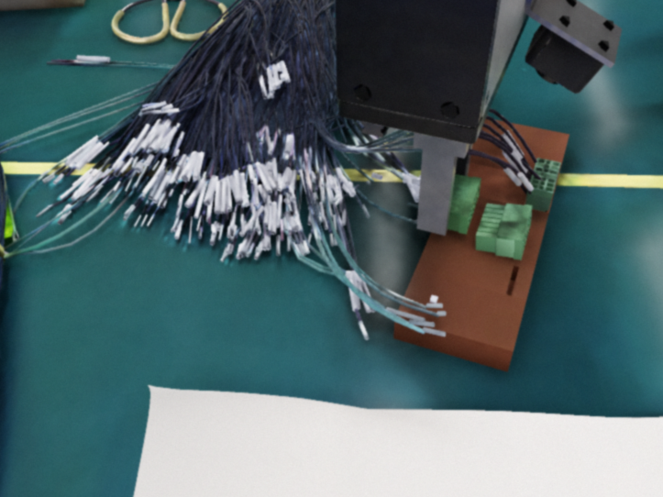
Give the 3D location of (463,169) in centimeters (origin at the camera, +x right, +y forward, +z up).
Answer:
(6.2, 31.7, 3.7)

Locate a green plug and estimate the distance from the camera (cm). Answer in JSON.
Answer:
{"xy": [494, 235], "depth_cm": 30.7}

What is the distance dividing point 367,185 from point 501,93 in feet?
0.413

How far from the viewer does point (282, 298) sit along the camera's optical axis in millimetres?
317

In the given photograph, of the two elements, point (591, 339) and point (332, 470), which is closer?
point (332, 470)

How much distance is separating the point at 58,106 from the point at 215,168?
0.139m

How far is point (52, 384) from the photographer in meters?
0.286

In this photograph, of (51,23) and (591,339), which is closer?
(591,339)

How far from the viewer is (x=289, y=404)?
0.232m

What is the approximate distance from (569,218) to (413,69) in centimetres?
19.2

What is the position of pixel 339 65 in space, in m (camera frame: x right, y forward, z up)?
(0.002, 0.199, 0.053)

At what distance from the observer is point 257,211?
0.347 m

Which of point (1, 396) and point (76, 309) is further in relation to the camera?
point (76, 309)

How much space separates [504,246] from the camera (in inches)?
12.03

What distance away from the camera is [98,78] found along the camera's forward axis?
0.460 meters

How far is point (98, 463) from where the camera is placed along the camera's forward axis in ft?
0.854

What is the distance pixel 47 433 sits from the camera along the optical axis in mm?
270

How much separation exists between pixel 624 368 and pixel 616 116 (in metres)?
0.191

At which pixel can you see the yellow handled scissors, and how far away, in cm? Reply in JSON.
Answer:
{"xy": [117, 16], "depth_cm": 51.3}
